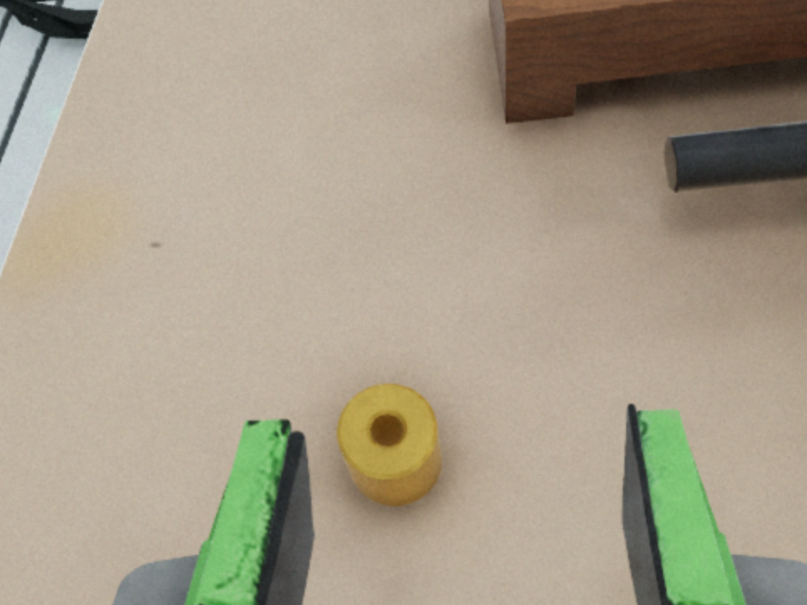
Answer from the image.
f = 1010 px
What's the distance between the black rod at (685, 156) and the yellow cylinder at (380, 471) (centimetres)? A rough figure will do. Answer in JSON.
=> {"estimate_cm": 12}
Would a 5 centimeters slot accommodate the yellow cylinder widthwise? Answer in JSON.
=> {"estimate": true}
Tell me the distance from the camera to the yellow cylinder. Give it in centimetres. A rough figure will do. Answer in JSON.
=> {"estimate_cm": 25}
